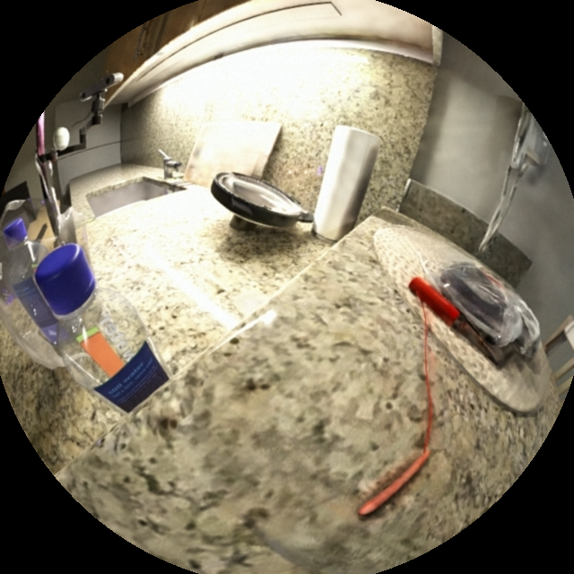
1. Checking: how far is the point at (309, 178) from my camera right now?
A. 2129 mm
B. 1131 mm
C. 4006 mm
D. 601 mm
D.
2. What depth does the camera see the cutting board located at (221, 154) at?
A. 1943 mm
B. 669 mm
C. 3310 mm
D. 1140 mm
B.
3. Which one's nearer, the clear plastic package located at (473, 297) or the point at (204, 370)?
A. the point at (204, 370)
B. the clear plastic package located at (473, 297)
A.
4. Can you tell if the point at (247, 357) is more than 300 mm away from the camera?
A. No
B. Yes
A.
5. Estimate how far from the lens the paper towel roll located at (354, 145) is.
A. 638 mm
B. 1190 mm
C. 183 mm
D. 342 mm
D.
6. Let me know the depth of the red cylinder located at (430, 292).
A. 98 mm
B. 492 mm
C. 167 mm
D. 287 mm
C.
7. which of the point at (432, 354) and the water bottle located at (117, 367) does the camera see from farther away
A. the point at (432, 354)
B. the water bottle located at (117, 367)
A.
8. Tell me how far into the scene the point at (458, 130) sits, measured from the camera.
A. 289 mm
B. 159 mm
A.
